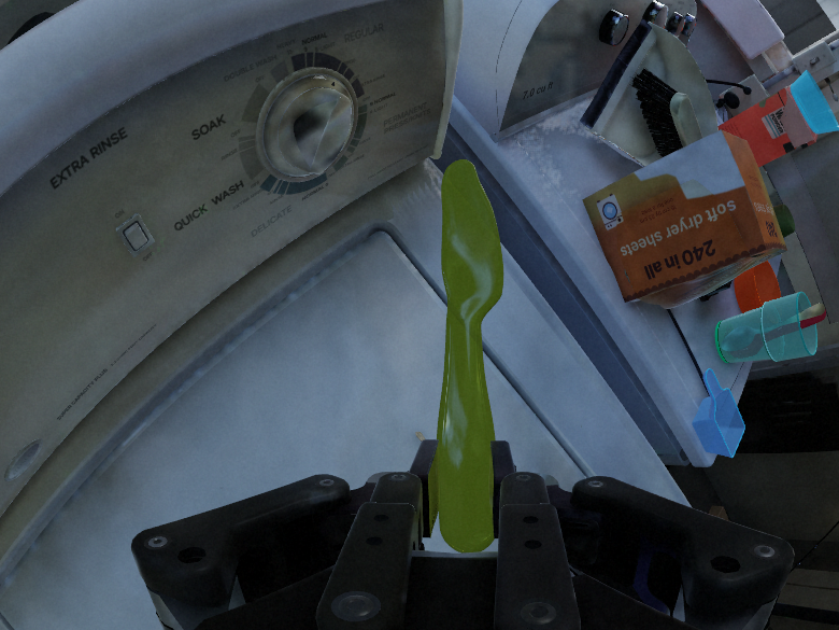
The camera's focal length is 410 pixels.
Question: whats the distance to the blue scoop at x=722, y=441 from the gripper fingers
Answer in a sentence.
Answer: The separation between the fingertips and the blue scoop at x=722, y=441 measures 43.4 centimeters.

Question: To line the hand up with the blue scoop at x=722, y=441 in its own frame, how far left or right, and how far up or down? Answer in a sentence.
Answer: To line the gripper up with the blue scoop at x=722, y=441 in its own frame, it should move 31.1 centimeters to the right and 10.3 centimeters down.

